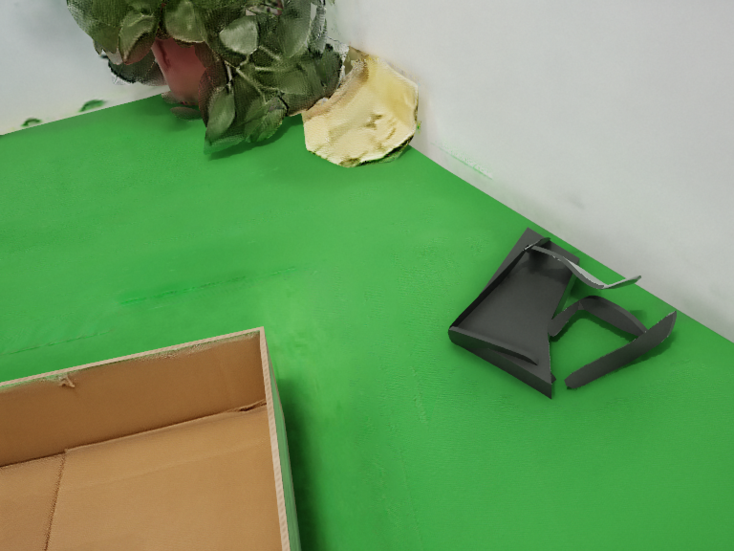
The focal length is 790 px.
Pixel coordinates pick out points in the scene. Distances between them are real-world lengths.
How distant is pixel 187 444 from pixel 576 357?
1.032ft

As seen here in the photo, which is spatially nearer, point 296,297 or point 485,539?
point 485,539

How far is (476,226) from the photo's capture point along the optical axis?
0.820m

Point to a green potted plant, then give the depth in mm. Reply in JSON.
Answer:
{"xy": [255, 90], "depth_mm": 1038}

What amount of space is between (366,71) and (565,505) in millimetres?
752

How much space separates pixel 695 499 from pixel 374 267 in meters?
0.372

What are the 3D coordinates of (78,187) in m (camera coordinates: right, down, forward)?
(-0.374, -0.115, 1.027)

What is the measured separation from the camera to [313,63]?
1055 mm

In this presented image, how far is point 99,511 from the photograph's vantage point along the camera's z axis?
1.849 feet

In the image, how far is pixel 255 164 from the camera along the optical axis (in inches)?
39.79

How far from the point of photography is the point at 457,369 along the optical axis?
0.647 meters

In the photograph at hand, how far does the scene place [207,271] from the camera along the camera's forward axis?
2.690 feet

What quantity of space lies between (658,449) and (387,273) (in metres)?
0.312

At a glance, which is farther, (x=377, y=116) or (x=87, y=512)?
(x=377, y=116)

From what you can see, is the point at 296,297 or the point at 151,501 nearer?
the point at 151,501

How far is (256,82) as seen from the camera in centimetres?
104.2

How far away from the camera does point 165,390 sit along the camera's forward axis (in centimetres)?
60.0

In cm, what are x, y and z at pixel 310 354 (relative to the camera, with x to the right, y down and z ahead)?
(-4.9, 6.9, 68.8)
